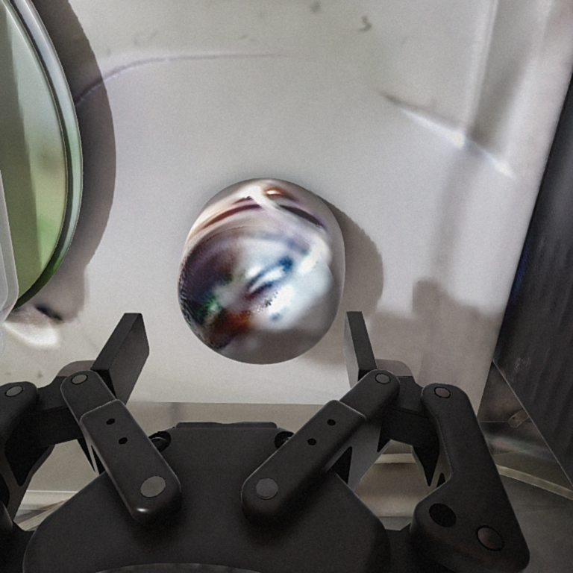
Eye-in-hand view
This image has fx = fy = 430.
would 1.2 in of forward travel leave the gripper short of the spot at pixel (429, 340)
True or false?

true

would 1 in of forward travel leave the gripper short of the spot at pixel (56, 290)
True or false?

true

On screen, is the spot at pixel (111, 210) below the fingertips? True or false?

False.

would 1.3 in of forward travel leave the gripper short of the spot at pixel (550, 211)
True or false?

true

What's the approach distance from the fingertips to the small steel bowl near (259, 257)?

About 0.4 in.

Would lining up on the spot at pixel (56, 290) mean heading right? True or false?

false

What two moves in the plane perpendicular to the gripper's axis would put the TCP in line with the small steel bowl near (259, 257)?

Shift 0.2 in to the right and 1.0 in up.

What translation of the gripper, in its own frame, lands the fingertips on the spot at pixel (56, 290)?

The TCP reaches the spot at pixel (56, 290) after a tool-frame translation of 5.2 in to the left, 1.2 in down and 3.0 in forward.

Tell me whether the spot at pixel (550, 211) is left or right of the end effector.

Easy: right.

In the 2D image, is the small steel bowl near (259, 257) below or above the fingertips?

In the 2D image, the small steel bowl near (259, 257) is above the fingertips.

